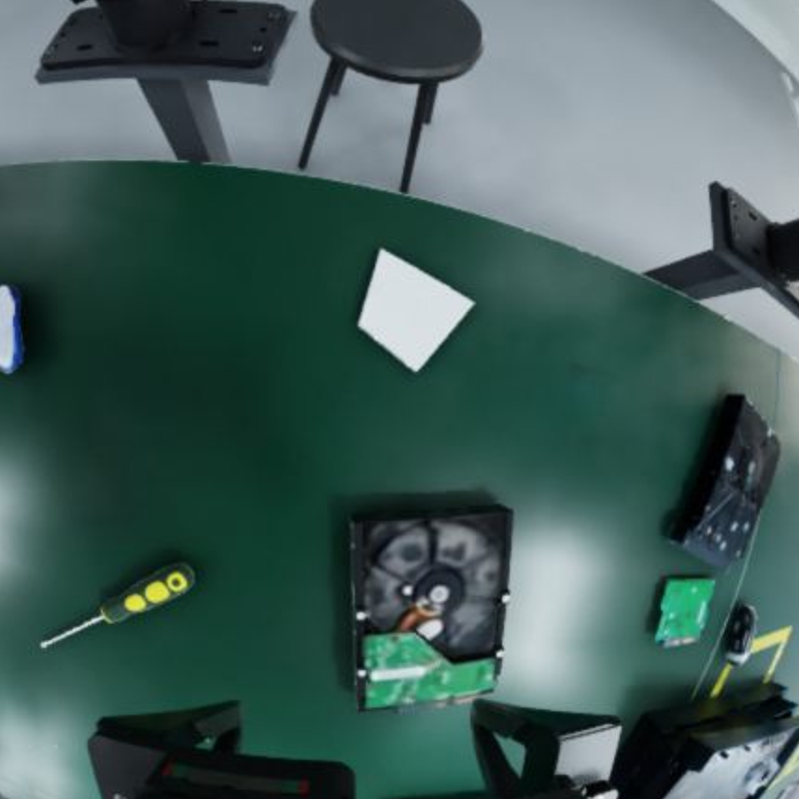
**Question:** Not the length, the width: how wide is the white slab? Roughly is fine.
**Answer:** About 6 cm

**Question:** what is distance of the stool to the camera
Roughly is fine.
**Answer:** About 53 cm

